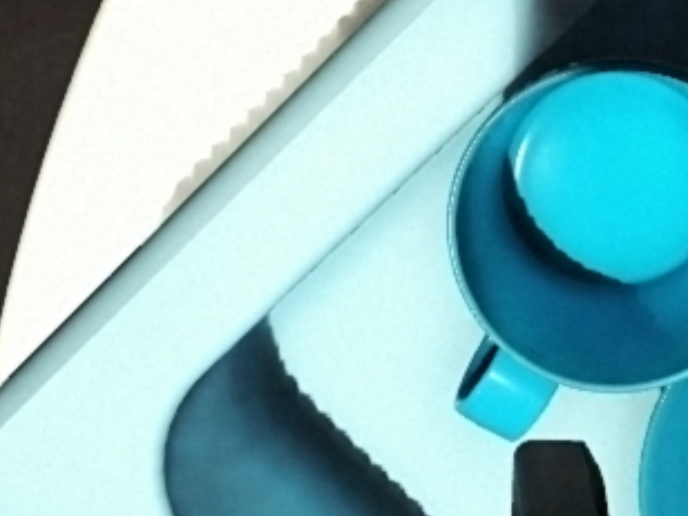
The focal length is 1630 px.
What's the distance between the spot at (572, 474) and the blue cup at (617, 168)? Report lengths in centimetres. Reply in plain English.
Straight-line distance, the spot at (572, 474) to the blue cup at (617, 168): 16.2 centimeters.
What's the distance between the spot at (593, 193) and the spot at (497, 427)? Report lengths in centimetres. Reply in plain English.
Straight-line distance, the spot at (593, 193) to the spot at (497, 427): 5.1 centimeters.
What's the distance between the spot at (302, 39) and the spot at (362, 228)? Report lengths in centimetres. Reply in plain English.
Straight-line distance, the spot at (302, 39) to the spot at (362, 228): 5.7 centimeters.
What's the distance between the spot at (517, 503) and the spot at (617, 342)? Report lengths in centimetres. Reply in plain English.
Straight-line distance, the spot at (517, 503) to the spot at (617, 342): 14.1 centimeters.
depth check: the spot at (572, 474) beyond the spot at (302, 39)?
No.
how far away is the blue cup at (617, 168) from the camera in this shot
Report lengths in centimetres. Answer in a sentence.
The blue cup at (617, 168) sits 31.1 centimeters from the camera.
I want to know how far the spot at (362, 228) is from the camera. Report lengths in centimetres. Answer in a sentence.
Looking through the camera, the spot at (362, 228) is about 32.1 centimeters away.
The spot at (517, 503) — depth? Report lengths in centimetres. Answer in a sentence.
The camera's distance to the spot at (517, 503) comes out to 16.3 centimeters.
